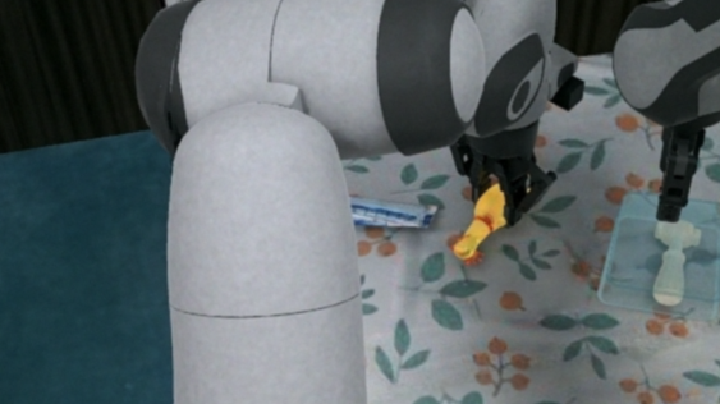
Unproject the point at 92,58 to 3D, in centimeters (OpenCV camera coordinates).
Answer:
(-41.8, -22.5, 183.5)

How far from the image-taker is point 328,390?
0.638 meters

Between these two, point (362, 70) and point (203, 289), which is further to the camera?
point (362, 70)

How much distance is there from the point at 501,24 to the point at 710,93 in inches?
8.36

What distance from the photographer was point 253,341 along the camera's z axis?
0.622m

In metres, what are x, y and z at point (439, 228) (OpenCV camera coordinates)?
(0.091, 0.030, 1.361)

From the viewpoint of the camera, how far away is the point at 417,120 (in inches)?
26.46

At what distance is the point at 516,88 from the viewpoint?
105.9 cm

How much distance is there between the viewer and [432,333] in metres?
1.259

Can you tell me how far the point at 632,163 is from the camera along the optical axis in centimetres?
141.9

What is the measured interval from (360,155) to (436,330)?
22.83 inches

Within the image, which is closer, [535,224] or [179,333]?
[179,333]

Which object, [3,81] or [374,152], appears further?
[3,81]

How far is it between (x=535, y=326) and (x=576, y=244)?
127mm

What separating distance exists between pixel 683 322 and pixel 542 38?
1.162 ft

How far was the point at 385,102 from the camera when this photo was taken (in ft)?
2.189

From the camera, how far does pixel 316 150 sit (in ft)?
2.082
